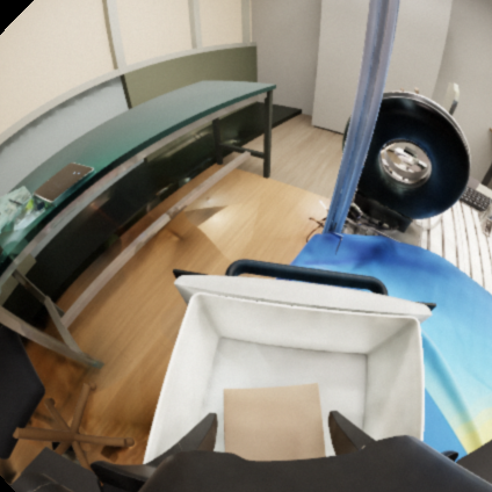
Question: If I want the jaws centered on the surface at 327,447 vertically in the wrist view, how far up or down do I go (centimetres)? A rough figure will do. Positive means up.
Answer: -6

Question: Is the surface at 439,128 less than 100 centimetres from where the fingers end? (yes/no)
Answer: Yes

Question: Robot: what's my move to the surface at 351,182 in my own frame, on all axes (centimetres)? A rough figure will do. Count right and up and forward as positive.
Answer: 11, 18, 20

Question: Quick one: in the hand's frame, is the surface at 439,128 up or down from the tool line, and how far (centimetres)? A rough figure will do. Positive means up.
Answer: 28

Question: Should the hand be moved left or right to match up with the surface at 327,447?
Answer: right

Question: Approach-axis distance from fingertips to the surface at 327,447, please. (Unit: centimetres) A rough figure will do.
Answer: 2

